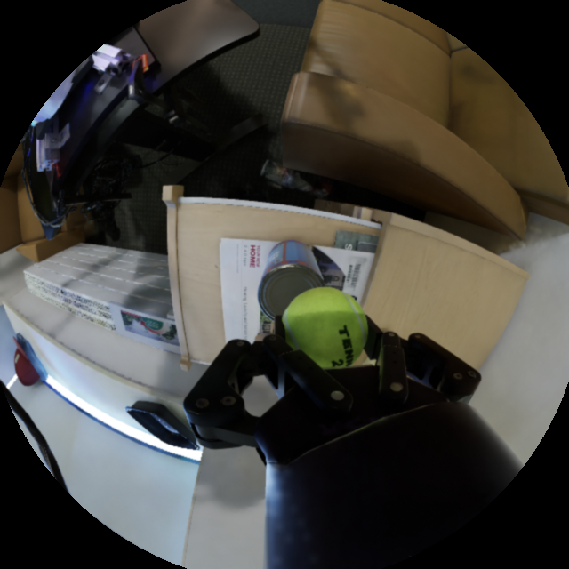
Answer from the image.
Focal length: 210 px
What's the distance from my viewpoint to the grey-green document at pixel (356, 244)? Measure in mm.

305 mm

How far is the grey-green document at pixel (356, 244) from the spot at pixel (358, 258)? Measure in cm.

2.2 cm

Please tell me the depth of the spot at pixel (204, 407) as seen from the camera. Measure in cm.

6.2 cm

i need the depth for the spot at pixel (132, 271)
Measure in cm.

66.2 cm

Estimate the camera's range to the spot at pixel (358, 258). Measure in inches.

12.2 in

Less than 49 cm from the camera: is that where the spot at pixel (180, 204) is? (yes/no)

yes

